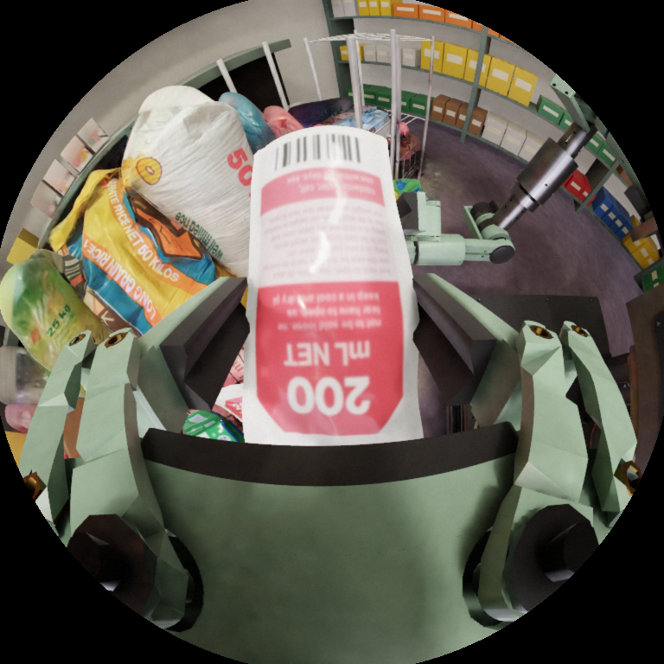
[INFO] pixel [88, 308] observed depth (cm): 30.7
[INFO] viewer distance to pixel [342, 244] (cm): 7.2
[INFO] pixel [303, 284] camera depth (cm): 7.6
